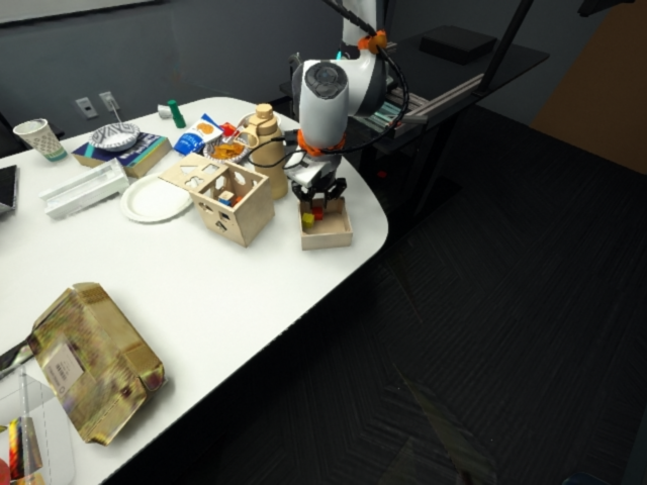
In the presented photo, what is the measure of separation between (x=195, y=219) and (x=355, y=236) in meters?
0.460

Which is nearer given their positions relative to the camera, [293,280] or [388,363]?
[293,280]

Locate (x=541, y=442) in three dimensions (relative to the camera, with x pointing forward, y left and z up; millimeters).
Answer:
(1077, -871, -800)

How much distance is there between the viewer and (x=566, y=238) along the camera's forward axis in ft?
5.627

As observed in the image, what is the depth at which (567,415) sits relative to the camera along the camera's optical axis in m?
1.136

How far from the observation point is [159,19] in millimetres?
1670

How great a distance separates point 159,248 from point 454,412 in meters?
1.292

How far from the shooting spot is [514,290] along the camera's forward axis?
58.26 inches

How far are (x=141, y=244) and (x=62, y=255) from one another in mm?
193

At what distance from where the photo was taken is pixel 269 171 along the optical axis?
70.7cm

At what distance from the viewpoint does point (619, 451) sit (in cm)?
107.2

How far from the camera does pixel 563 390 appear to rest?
1.192m

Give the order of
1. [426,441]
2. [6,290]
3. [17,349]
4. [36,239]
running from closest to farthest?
[17,349] < [6,290] < [36,239] < [426,441]

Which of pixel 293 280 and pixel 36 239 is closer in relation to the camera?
pixel 293 280

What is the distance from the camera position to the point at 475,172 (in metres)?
2.089

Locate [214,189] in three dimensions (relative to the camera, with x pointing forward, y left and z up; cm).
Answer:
(67.8, 28.8, 14.0)

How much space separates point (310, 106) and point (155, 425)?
24.19 inches
